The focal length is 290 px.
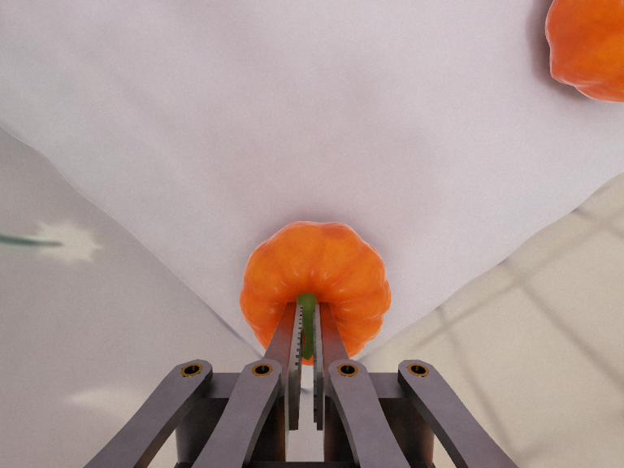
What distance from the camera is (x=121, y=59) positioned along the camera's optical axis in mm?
158

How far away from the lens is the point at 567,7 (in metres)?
0.12

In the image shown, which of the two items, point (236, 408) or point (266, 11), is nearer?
point (236, 408)

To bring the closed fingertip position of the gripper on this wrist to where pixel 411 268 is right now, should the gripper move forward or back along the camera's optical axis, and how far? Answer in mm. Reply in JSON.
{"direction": "forward", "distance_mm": 57}

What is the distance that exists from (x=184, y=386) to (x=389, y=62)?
17.2cm

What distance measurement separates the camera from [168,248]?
0.20 meters

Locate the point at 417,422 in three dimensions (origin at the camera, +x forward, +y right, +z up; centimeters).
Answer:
(8.1, 2.9, -5.2)

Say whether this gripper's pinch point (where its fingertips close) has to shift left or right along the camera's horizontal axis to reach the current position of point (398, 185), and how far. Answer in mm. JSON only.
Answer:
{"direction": "right", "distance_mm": 55}

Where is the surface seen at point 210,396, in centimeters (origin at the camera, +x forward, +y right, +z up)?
(8.0, -2.7, -4.4)

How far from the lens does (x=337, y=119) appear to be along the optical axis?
168 millimetres

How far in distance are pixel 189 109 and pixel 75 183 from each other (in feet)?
0.29

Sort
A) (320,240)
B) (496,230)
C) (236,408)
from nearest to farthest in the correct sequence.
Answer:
(236,408) → (320,240) → (496,230)

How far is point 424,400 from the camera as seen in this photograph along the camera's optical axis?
72 millimetres

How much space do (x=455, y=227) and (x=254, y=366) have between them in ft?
0.52

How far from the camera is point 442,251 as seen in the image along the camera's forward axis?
0.20 m

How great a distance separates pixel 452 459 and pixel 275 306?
0.10m

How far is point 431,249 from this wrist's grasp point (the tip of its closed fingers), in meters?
0.10

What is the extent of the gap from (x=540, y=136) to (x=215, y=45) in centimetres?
18.9

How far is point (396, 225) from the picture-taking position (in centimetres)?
19.1

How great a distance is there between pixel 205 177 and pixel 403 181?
0.12 m

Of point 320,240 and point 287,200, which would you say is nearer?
point 320,240

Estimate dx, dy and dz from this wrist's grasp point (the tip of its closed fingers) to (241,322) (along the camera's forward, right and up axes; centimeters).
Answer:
(7.4, -5.0, -2.0)

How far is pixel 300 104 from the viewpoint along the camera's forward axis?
166mm

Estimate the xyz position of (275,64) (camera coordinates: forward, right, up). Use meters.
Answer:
(0.159, -0.020, 0.091)

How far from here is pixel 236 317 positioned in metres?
0.22

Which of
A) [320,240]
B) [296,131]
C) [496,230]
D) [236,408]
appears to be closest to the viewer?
[236,408]
